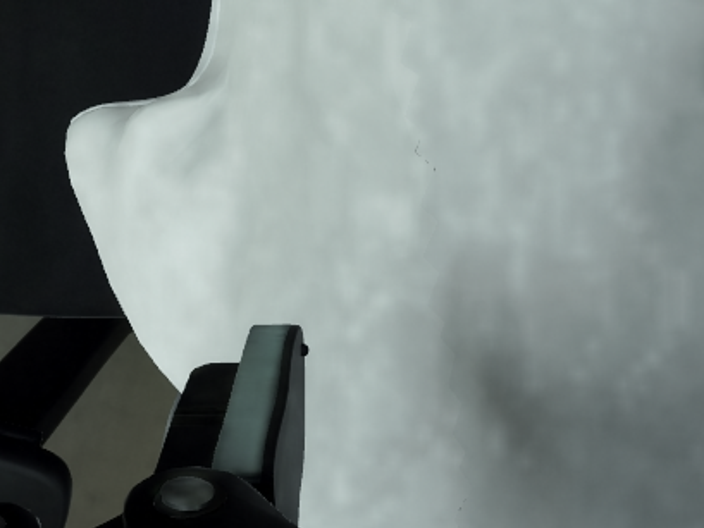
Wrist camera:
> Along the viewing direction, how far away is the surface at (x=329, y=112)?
19.6 centimeters
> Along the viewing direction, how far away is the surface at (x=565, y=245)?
15.9 centimeters
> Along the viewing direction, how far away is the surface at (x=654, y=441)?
16.0 centimeters
